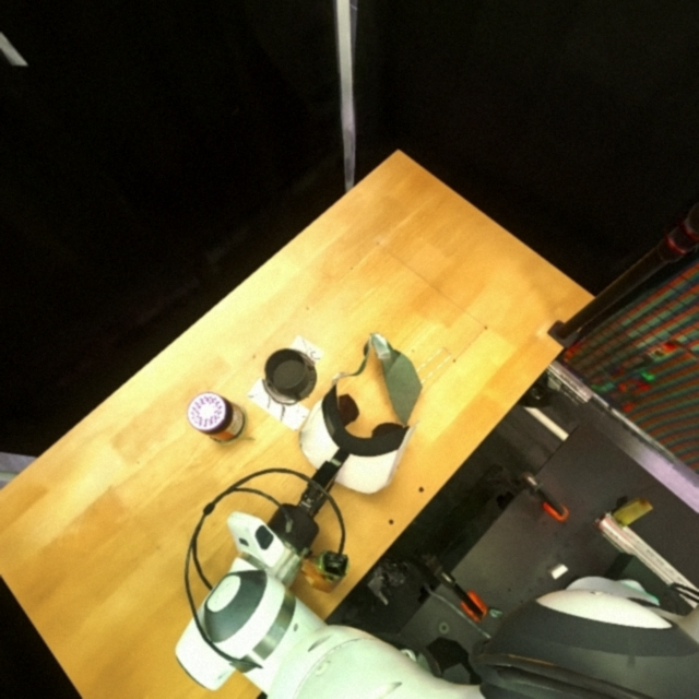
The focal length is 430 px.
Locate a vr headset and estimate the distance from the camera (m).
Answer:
(368, 463), 0.732 m

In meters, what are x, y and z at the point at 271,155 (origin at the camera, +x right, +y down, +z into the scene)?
(-0.209, -0.520, 1.156)

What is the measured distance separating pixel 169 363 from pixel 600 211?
971 mm

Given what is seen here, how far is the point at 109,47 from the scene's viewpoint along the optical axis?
700 mm

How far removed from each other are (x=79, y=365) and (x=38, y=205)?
0.546 metres

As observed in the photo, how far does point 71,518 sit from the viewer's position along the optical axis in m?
0.803

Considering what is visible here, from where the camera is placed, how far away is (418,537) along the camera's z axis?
1.571 meters

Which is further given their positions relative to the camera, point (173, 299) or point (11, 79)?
point (173, 299)

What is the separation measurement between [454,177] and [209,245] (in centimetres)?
69.5

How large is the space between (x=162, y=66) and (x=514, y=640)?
963mm

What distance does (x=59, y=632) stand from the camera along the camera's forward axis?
74.3 centimetres

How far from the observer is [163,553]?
0.781m

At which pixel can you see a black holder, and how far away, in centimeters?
[282, 397], 86.1 centimeters

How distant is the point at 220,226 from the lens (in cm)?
120.0

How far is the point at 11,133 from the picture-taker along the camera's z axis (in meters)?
0.627

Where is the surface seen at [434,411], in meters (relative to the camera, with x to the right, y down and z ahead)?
(0.168, 0.122, 0.855)

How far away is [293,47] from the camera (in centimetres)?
93.7

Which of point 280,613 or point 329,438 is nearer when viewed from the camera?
point 280,613

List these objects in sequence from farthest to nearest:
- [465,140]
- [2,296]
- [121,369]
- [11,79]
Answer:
[121,369] → [465,140] → [2,296] → [11,79]
